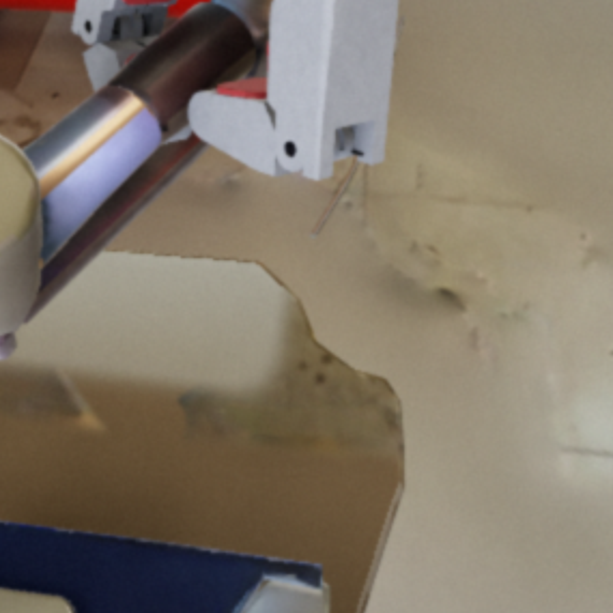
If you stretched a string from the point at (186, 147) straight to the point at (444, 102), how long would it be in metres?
1.93
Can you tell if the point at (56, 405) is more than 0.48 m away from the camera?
Yep
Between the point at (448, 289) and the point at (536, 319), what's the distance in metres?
0.19
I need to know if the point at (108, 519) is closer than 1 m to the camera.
Yep
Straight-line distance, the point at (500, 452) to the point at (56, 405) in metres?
1.13
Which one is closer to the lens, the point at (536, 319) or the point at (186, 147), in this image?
point at (186, 147)
